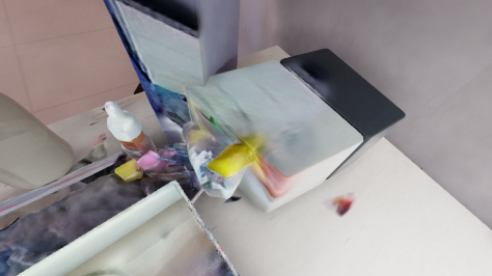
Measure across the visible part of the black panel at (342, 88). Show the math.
Physical span ≈ 8.5 cm
Edges: (327, 48), (367, 150)
Span in pixels = sqrt((367 - 327)^2 + (150 - 48)^2) = 110 px
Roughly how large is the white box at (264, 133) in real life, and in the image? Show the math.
Physical span ≈ 10.3 cm
Edges: (206, 83), (321, 183)
Span in pixels = sqrt((321 - 206)^2 + (183 - 83)^2) = 152 px
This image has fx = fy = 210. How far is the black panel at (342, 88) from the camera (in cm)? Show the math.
Distance from the camera = focal length * physical span / span in pixels = 210 * 8.5 / 110 = 16.2 cm
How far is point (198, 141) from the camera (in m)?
0.134
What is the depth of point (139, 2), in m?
0.084
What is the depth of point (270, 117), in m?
0.117
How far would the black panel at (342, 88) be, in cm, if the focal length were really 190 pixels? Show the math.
Distance from the camera = focal length * physical span / span in pixels = 190 * 8.5 / 110 = 14.7 cm
